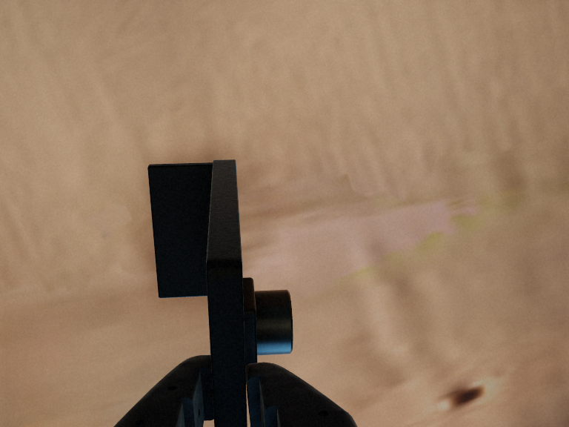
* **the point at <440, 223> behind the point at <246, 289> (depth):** 7.3 cm
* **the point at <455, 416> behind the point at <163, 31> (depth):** 4.3 cm
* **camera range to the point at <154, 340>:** 21.6 cm
